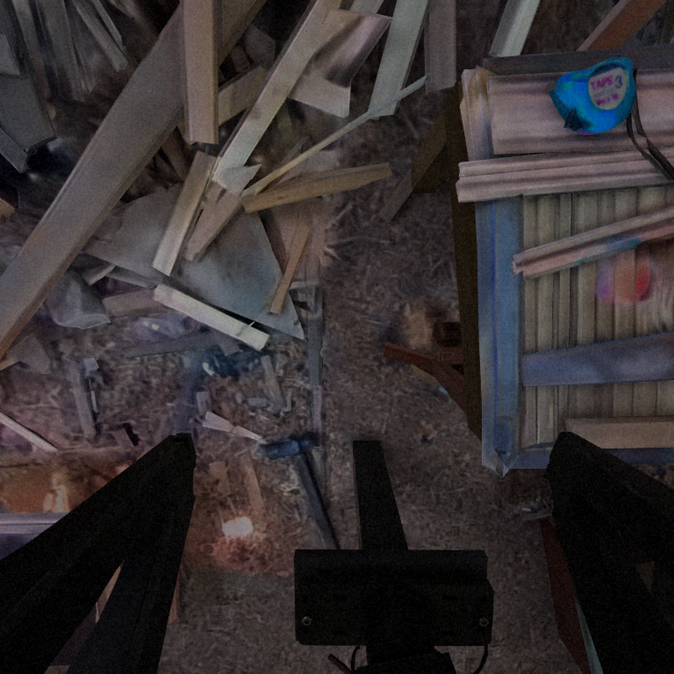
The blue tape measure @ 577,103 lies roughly 0.365m from the fingertips.
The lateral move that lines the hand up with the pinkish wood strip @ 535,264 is 0.185m right.
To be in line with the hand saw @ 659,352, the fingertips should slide 0.316m right.
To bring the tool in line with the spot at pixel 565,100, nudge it right.
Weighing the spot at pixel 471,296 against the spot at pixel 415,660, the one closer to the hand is the spot at pixel 415,660.
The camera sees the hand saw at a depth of 0.375m.
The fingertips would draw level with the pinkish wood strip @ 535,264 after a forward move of 0.279m.
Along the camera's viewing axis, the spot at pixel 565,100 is 0.316m out.
